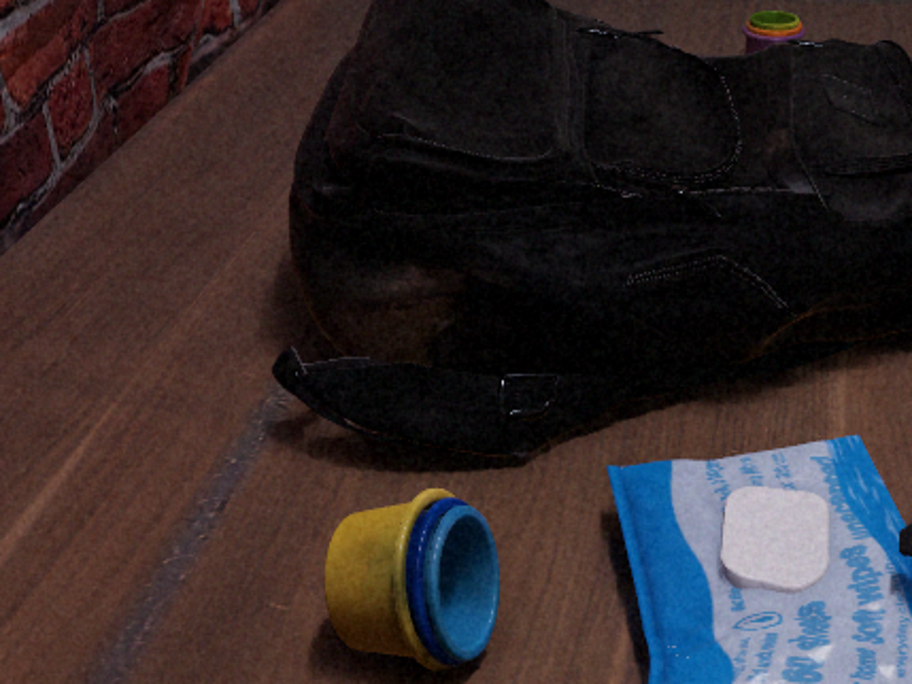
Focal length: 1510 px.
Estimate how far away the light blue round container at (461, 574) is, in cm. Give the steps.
Actual size ≈ 7.3 cm
Edge pixels: (461, 506), (461, 660)
Size in the image = 660 - 506 = 154 px
Distance from the camera = focal length * actual size / size in the image = 1510 * 7.3 / 154 = 71.6 cm
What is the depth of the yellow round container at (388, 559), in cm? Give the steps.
Actual size ≈ 7.1 cm
Edge pixels: (385, 654), (390, 505)
Size in the image = sqrt((390 - 385)^2 + (654 - 505)^2) = 149 px
Distance from the camera = focal length * actual size / size in the image = 1510 * 7.1 / 149 = 72.0 cm
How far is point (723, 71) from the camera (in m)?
1.104
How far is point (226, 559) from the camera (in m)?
0.812
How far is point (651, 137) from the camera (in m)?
0.969
